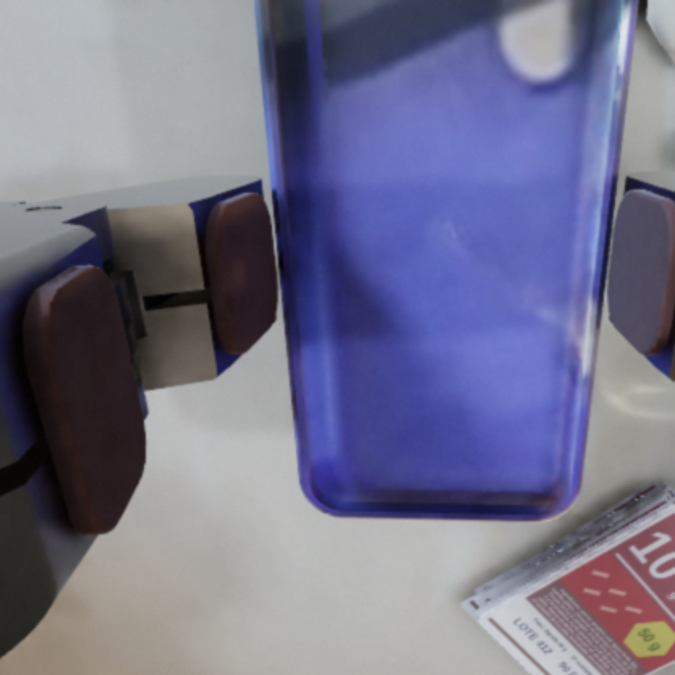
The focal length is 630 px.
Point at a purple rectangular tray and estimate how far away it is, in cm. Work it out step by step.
Pixel: (500, 114)
Opposite edges: (278, 261), (608, 261)
Size in pixels = 608 - 278 = 330 px
Real size ≈ 7.8 cm
Distance = focal length · real size / size in pixels = 630 · 7.8 / 330 = 14.9 cm
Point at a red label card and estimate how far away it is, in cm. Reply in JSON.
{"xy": [590, 633], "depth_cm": 25.8}
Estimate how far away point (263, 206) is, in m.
0.136
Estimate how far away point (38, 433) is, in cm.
6.4
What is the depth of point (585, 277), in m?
0.157
